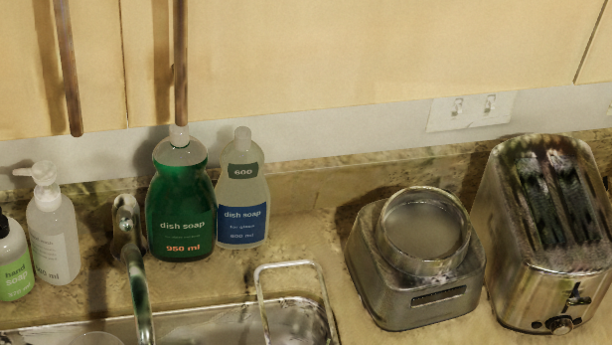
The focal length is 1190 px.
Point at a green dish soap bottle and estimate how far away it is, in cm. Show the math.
Position in the image: (167, 218)
Edge pixels: (145, 199), (216, 199)
Size in pixels = 216 - 145 = 71 px
Real size ≈ 9.5 cm
Depth = focal length × real size / size in pixels = 1190 × 9.5 / 71 = 159.2 cm
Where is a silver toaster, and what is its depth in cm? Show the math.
Position in the image: (566, 204)
Edge pixels: (520, 136), (574, 329)
Size in pixels = √((574 - 520)² + (329 - 136)²) = 200 px
Real size ≈ 27.3 cm
Depth = focal length × real size / size in pixels = 1190 × 27.3 / 200 = 162.4 cm
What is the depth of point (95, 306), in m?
1.650
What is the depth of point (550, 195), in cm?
158.7
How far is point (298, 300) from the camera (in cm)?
169.8
